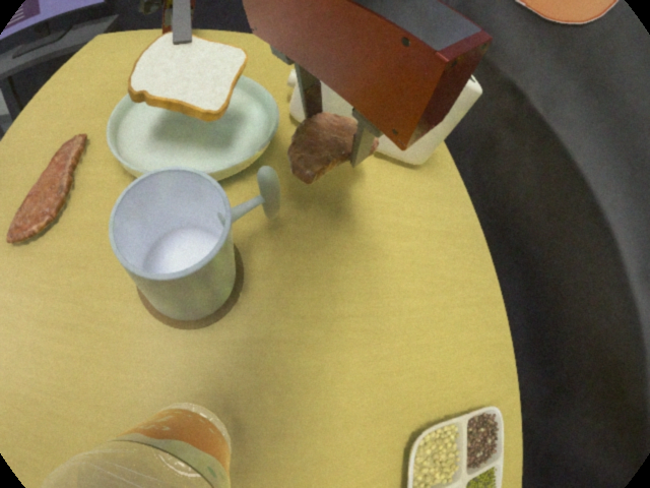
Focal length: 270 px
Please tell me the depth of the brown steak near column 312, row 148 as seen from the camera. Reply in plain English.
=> 22.8 cm or so.
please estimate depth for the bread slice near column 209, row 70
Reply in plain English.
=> 20.6 cm or so.
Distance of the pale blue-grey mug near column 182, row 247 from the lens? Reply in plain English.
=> 21.2 cm or so.
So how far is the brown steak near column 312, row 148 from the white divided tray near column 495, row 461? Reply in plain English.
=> Around 40.2 cm.
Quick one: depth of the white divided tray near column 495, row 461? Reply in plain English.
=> 19.3 cm or so.
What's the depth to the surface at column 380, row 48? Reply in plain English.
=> That's 9.3 cm.
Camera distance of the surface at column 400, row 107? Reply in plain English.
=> It's 11.5 cm away.
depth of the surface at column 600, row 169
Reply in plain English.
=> The surface at column 600, row 169 sits about 21.9 cm away.
